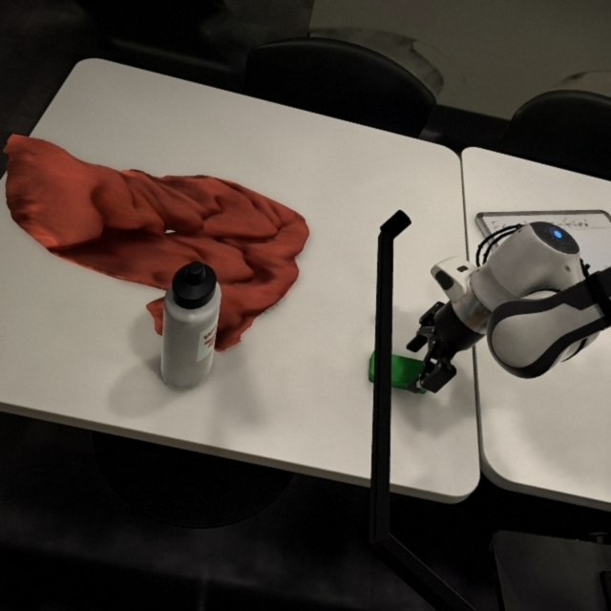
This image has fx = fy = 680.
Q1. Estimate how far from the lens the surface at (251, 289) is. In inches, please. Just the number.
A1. 47.5

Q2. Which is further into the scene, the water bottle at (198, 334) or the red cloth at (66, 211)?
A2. red cloth

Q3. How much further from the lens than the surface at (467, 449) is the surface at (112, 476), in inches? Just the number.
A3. 23.2

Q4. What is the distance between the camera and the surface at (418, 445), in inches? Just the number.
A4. 42.7

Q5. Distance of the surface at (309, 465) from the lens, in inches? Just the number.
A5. 40.2

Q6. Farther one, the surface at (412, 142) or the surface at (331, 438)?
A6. surface at (412, 142)

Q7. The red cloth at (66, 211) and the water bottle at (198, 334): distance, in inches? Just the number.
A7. 16.6

